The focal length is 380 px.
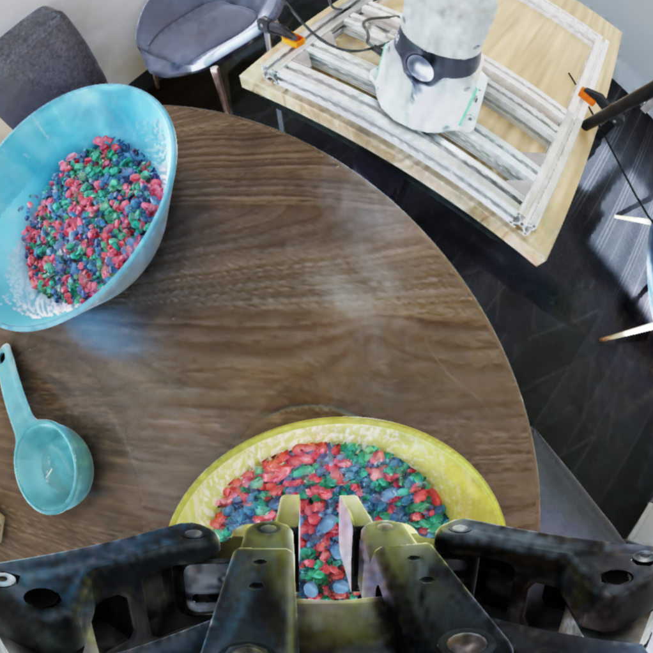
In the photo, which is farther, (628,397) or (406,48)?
(628,397)

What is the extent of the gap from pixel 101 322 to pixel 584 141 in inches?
32.42

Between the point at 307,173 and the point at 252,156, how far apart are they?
43mm

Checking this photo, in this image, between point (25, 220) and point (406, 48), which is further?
point (406, 48)

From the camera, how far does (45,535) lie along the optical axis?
0.20 m

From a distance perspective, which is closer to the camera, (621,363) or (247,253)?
(247,253)

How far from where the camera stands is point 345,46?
1.936 feet

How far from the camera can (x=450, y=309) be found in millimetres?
245

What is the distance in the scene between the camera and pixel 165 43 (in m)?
1.11

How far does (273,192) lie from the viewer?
0.26 metres

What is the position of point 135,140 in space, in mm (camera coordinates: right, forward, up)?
(-135, 229, 135)

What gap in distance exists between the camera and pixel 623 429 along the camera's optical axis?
1.26 m

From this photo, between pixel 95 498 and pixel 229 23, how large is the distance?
158.8 cm

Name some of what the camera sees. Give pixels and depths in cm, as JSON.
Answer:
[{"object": "blue scoop", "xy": [48, 451], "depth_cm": 21.1}, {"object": "yellow bowl", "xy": [440, 459], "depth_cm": 17.1}, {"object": "pebbles", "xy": [93, 193], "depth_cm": 23.0}]

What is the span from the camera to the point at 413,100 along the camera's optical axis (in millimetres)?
463

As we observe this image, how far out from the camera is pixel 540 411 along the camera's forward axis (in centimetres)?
125.9

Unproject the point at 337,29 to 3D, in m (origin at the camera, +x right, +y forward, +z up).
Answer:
(0.030, 0.571, 0.559)

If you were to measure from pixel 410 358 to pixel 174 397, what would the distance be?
15.3 cm
